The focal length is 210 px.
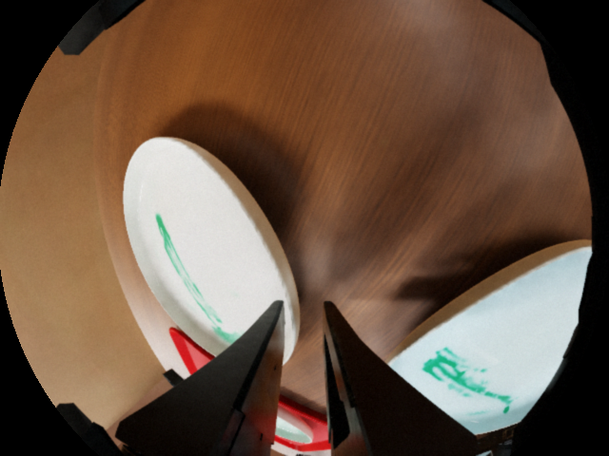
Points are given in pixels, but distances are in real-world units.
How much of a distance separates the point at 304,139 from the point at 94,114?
399 millimetres

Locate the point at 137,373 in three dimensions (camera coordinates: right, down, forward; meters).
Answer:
(-0.723, 0.632, 0.553)

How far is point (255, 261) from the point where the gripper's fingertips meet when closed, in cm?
3.9

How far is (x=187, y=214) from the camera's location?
0.125 m

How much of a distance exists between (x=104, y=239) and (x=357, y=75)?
1.761 ft

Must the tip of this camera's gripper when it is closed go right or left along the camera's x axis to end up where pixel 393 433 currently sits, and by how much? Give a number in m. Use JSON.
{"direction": "right", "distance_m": 0.016}

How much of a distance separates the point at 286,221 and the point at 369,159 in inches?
1.89

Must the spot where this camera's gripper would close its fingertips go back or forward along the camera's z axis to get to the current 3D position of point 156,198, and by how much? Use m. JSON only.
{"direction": "forward", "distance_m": 0.046}

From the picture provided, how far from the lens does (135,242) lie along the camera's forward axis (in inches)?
6.43

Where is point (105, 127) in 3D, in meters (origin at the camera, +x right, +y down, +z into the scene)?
(-0.274, -0.138, 0.174)

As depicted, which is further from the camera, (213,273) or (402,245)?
(213,273)

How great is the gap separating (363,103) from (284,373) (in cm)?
21.0

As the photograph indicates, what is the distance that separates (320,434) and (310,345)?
25.3cm

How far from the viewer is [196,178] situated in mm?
109

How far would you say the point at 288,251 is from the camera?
107 millimetres

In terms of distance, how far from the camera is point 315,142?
0.267ft

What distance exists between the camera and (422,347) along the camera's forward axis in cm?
8.6

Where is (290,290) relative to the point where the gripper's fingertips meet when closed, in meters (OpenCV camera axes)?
(-0.005, -0.014, -0.005)

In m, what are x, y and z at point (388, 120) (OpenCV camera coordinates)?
(0.031, -0.040, 0.067)

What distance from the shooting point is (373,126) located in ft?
0.229

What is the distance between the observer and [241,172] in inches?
4.02

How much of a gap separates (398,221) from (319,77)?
67 mm

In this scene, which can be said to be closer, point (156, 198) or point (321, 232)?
point (321, 232)

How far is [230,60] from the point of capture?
8.1cm
